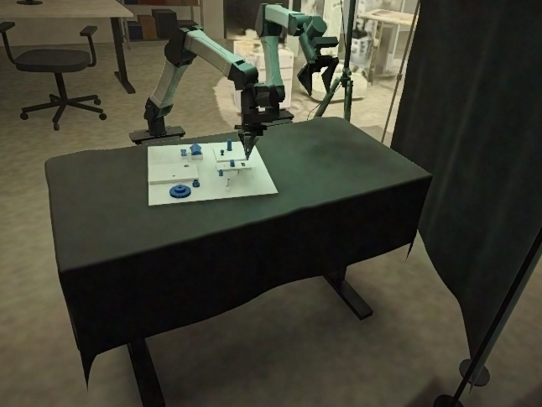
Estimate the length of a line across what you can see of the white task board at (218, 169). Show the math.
Real size ≈ 38.1 cm
Edge pixels: (148, 177), (265, 165)
Size in the image = √((265 - 148)² + (177 - 165)²) = 118 px
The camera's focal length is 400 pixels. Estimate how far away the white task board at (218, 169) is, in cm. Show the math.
Distance = focal length × real size / size in the image = 400 × 38.1 / 118 = 129.2 cm
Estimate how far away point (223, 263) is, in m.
1.151
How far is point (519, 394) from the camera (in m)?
1.595
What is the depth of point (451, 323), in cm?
187.1
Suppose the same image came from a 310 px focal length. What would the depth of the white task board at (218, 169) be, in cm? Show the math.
Distance = focal length × real size / size in the image = 310 × 38.1 / 118 = 100.1 cm
